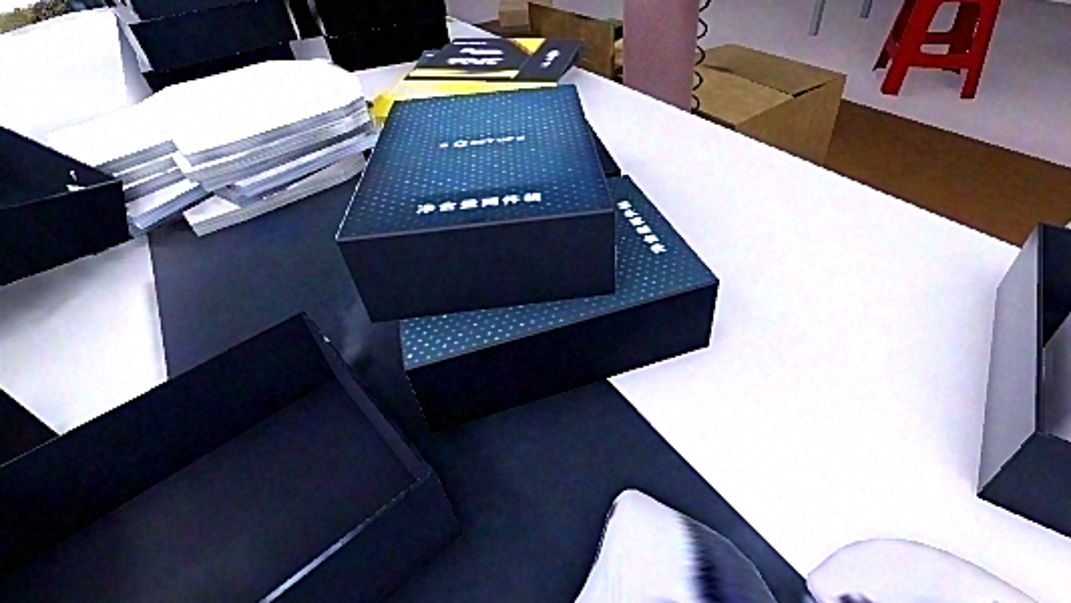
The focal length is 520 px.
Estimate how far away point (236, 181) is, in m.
0.434
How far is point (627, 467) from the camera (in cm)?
25.6
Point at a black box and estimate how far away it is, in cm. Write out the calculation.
Location: (497, 226)
Opposite edges: (345, 216), (608, 185)
Size in pixels = √((608 − 345)² + (216 − 185)²) = 265 px
Real size ≈ 12.7 cm
Depth = focal length × real size / size in pixels = 520 × 12.7 / 265 = 24.9 cm
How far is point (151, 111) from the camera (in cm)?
48.4
